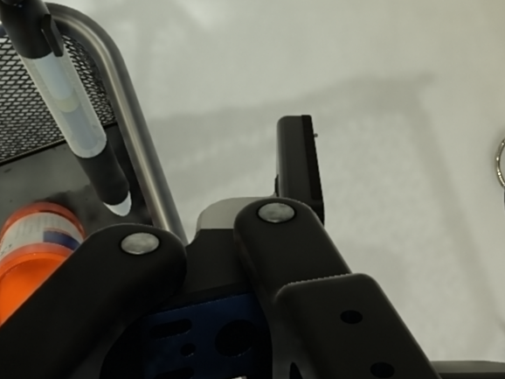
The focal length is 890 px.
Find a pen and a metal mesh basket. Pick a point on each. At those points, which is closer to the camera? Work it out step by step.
Pen: pixel (30, 30), depth ≈ 18.6 cm
Metal mesh basket: pixel (3, 191), depth ≈ 30.1 cm
Depths: 18.6 < 30.1
Answer: pen
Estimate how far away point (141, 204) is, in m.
0.301
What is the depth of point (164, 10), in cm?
30.6
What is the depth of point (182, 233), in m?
0.196
